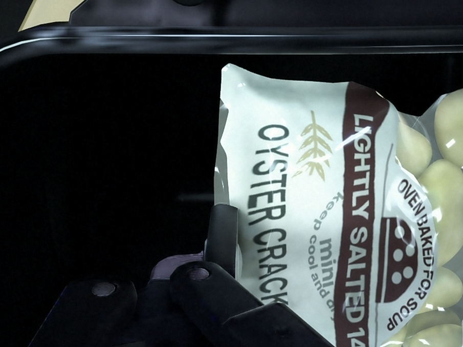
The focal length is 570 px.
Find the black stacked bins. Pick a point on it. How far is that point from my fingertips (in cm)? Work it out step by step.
Where the fingertips would meet: at (360, 222), depth ≈ 17.2 cm
Black stacked bins: at (86, 111), depth ≈ 21.8 cm
Forward = object depth − fingertip depth = 21.8 − 17.2 = 4.6 cm
Right of the fingertips ≈ -9.7 cm
Down from the fingertips ≈ -4.1 cm
Straight-line distance = √(forward² + right² + down²) = √(4.6² + (-9.7)² + (-4.1)²) = 11.5 cm
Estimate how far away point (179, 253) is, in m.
0.269
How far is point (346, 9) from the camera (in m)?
0.112
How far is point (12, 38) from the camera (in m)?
0.111
